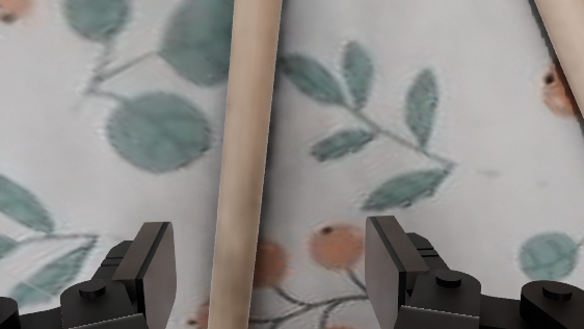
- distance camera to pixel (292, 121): 21 cm
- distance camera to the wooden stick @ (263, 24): 19 cm
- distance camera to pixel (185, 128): 21 cm
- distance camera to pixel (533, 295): 11 cm
